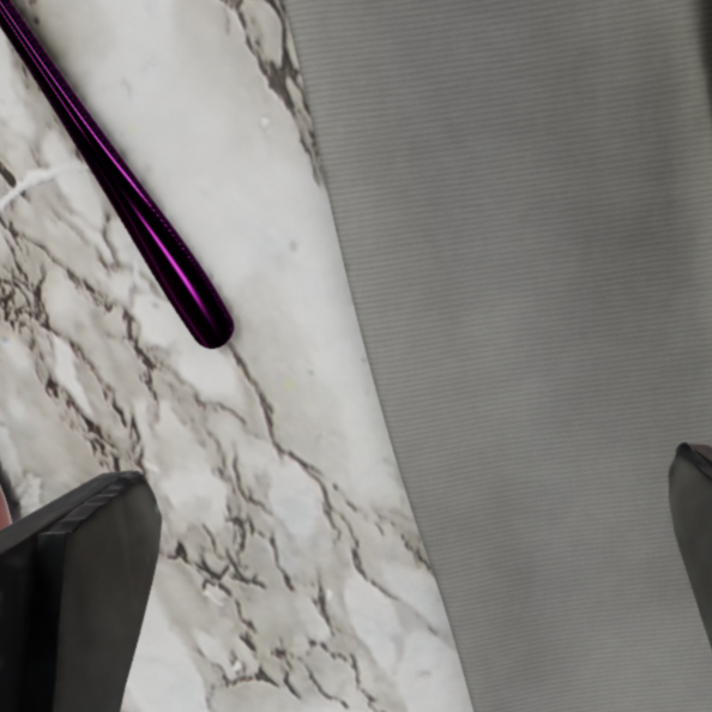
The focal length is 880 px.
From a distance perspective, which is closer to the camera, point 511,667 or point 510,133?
point 510,133

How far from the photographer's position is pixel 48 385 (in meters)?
0.234

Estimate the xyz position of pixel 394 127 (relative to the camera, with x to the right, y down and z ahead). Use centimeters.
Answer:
(0.9, -5.1, 19.4)

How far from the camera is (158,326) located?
224mm

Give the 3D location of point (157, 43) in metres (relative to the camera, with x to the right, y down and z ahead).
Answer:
(-0.046, -0.072, 0.203)

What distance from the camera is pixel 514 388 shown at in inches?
8.22

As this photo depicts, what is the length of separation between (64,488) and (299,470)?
64 mm

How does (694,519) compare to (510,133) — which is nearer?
(694,519)

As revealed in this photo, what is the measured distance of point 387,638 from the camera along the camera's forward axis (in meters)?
0.240

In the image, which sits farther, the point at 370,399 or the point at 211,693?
the point at 211,693

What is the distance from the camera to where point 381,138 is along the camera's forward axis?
194 millimetres

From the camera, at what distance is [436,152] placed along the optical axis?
7.67 inches

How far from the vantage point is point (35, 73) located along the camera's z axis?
20.5 cm

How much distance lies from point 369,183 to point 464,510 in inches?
3.26

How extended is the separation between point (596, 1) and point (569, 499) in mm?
116

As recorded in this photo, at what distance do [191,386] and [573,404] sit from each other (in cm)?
9.6

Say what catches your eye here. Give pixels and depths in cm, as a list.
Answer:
- purple utensil (158, 251): 21.4 cm

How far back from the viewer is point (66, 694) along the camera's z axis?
0.117 metres
